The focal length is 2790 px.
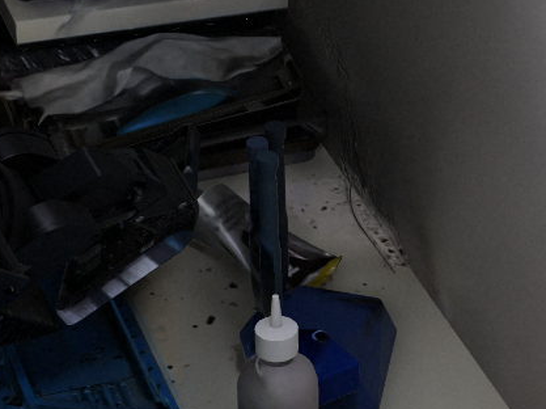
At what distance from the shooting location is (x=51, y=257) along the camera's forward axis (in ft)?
3.985

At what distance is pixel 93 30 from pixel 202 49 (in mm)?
64

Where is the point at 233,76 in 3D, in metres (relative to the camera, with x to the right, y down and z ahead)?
(-0.021, -0.069, 1.517)

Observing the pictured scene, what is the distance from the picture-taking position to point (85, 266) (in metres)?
1.384

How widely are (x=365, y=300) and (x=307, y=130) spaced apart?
16.9 centimetres

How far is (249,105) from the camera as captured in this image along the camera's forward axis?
152.1cm

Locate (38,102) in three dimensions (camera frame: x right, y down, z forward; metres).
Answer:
(-0.128, -0.055, 1.528)

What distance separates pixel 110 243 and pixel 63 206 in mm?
199

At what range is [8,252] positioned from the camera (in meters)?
1.159

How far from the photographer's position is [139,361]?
55.34 inches

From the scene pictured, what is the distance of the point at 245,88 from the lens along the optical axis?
154.3cm

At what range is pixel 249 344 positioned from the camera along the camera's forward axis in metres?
1.377

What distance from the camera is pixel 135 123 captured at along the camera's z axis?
152.3 centimetres

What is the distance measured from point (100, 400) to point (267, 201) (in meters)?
0.140
